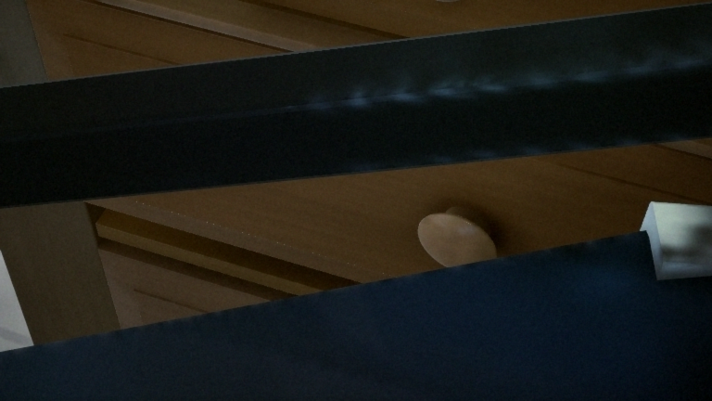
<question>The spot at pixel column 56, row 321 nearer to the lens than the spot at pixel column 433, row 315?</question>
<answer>Nope</answer>
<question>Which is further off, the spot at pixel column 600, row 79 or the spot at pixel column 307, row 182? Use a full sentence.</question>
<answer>Of the two, the spot at pixel column 600, row 79 and the spot at pixel column 307, row 182, the farther is the spot at pixel column 307, row 182.</answer>
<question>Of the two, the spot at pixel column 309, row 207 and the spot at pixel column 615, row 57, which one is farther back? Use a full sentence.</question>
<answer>As for the spot at pixel column 309, row 207 and the spot at pixel column 615, row 57, the farther away is the spot at pixel column 309, row 207.</answer>
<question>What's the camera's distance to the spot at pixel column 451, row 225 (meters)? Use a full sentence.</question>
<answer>The spot at pixel column 451, row 225 sits 1.075 m from the camera.</answer>
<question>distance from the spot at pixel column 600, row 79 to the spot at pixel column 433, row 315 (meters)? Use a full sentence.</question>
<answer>The distance separating the spot at pixel column 600, row 79 and the spot at pixel column 433, row 315 is roughly 0.064 m.</answer>
